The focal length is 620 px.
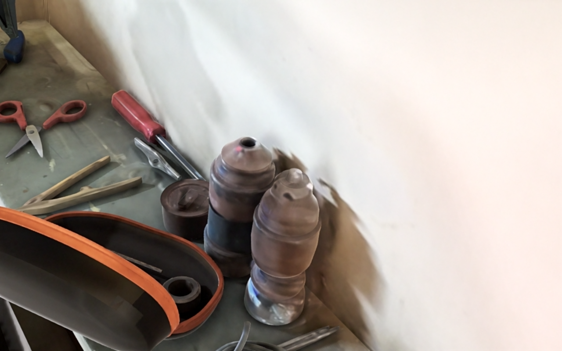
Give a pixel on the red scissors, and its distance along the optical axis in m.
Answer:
[30, 131], 0.694 m

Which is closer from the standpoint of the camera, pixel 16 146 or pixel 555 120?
pixel 555 120

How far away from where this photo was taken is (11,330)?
1.378 metres

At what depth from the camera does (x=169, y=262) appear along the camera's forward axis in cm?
54.0

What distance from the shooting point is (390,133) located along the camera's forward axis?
0.386 meters

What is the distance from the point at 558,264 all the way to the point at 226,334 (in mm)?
268

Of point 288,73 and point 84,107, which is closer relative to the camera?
point 288,73

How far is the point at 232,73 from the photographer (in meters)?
0.522

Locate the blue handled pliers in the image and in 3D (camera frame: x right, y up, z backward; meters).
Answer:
[11,51], at (-0.355, 0.163, -0.823)

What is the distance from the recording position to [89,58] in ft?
2.728

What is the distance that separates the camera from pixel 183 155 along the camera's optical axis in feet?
2.187

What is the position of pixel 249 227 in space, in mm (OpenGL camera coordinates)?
(-25, -42, -505)

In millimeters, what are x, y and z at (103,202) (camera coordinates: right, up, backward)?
(-174, -27, -614)

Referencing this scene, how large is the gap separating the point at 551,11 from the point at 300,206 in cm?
21.7

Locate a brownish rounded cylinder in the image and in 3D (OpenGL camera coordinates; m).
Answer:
(282, 211), at (0.001, -0.025, -0.439)

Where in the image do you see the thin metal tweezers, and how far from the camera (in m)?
(293, 343), 0.484 m

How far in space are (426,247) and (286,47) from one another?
17.1cm

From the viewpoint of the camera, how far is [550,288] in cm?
32.5

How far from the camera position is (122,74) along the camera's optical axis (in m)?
0.744

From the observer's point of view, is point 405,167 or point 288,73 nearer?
point 405,167

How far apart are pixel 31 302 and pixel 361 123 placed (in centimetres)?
26.1

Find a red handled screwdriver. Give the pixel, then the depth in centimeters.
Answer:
(138, 110), 70.1 centimeters
